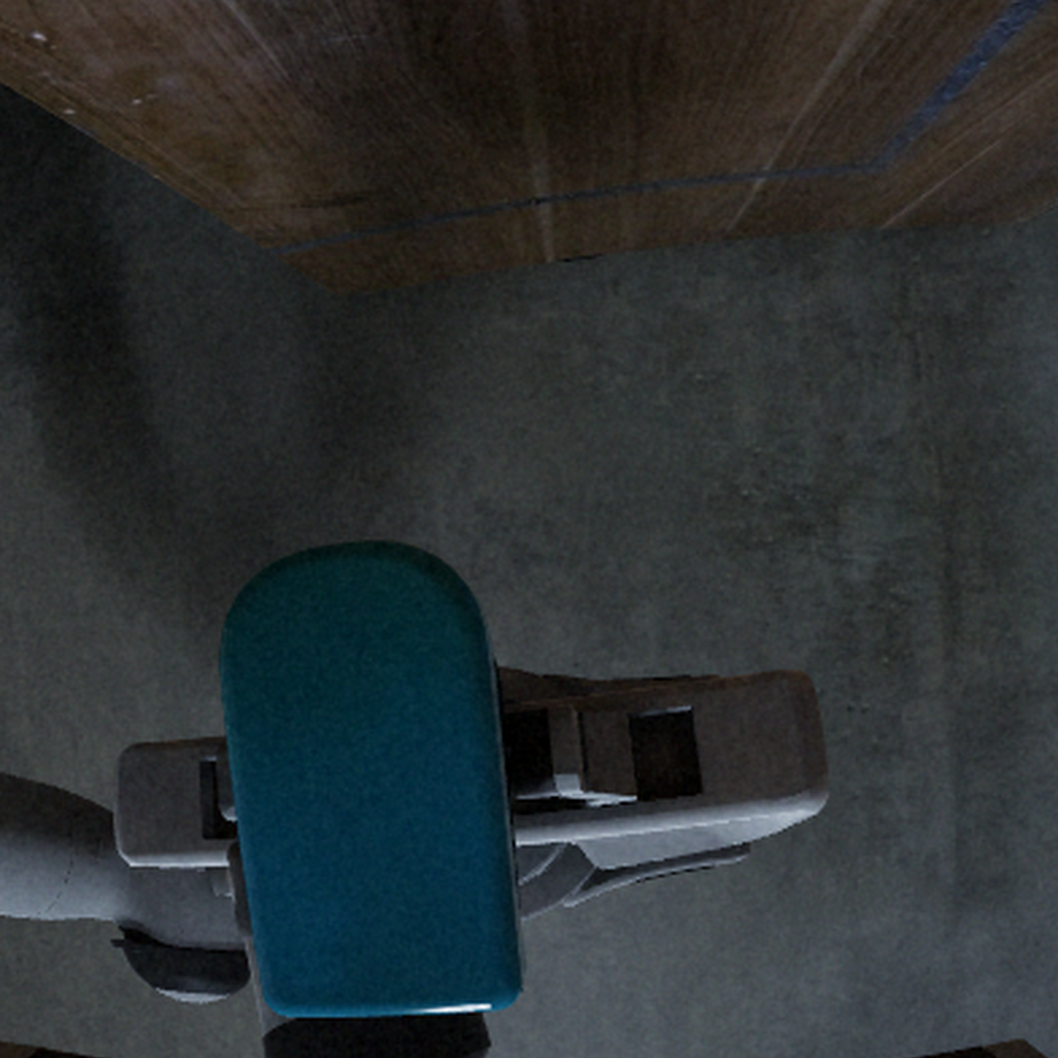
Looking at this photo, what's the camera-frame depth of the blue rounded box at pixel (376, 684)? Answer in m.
The blue rounded box at pixel (376, 684) sits about 0.170 metres away.
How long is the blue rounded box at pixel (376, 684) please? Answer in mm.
90 millimetres or so.
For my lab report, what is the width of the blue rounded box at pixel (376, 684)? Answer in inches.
Roughly 2.1 inches.
